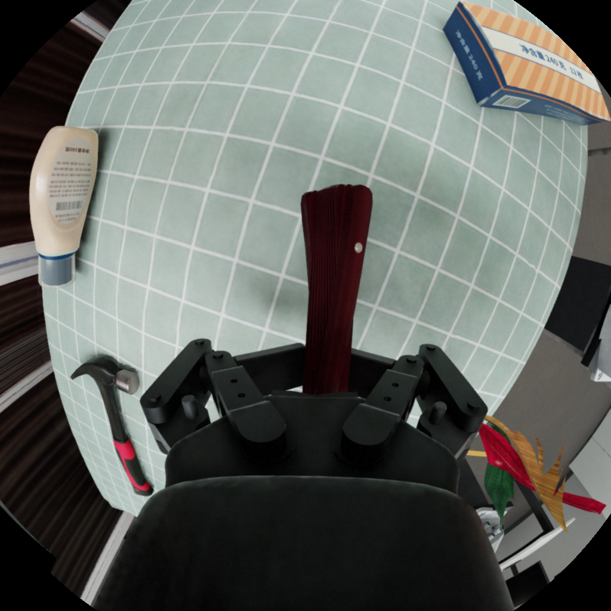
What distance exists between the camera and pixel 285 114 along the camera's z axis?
15.4 centimetres

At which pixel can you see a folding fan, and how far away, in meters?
(342,266), 0.093 meters

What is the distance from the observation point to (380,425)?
59mm

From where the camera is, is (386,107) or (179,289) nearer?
(386,107)

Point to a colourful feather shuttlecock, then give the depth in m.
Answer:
(502, 471), 0.116 m

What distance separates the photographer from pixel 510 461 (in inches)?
4.27

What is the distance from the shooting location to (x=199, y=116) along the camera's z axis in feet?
0.503

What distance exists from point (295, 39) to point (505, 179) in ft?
0.710

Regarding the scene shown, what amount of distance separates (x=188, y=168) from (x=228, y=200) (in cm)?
4.7

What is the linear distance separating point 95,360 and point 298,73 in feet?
1.126

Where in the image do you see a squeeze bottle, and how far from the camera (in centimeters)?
(67, 184), 13.0 centimeters

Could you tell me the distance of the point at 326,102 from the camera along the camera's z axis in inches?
5.88

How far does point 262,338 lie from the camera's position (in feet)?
0.680

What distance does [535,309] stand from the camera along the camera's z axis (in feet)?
0.615

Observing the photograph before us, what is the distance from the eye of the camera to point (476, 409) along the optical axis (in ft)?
0.225

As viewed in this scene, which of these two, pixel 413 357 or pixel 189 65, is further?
pixel 189 65

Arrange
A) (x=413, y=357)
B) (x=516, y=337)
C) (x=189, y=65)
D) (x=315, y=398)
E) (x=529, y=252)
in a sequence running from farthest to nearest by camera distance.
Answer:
1. (x=516, y=337)
2. (x=529, y=252)
3. (x=189, y=65)
4. (x=413, y=357)
5. (x=315, y=398)

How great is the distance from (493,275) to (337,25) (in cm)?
26.3

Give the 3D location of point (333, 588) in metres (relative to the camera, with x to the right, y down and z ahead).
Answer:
(0.003, 0.026, 0.013)

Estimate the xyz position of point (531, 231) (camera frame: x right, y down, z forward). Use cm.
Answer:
(21.5, -7.0, 16.7)
